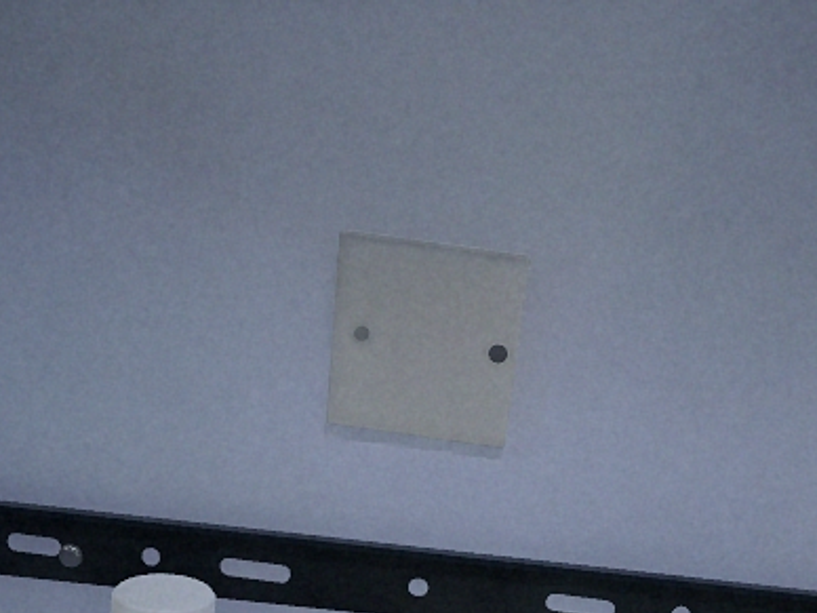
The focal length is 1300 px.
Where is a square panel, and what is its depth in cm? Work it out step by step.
Pixel: (394, 365)
Edge pixels: (409, 435), (435, 242)
Size in the image = √((435 - 409)² + (435 - 242)²) = 195 px
Real size ≈ 8.7 cm
Distance = focal length × real size / size in the image = 1300 × 8.7 / 195 = 58.0 cm
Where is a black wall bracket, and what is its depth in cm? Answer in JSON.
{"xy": [203, 548], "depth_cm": 59.7}
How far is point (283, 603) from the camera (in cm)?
60.4
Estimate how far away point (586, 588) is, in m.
0.605
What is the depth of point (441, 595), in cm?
60.4
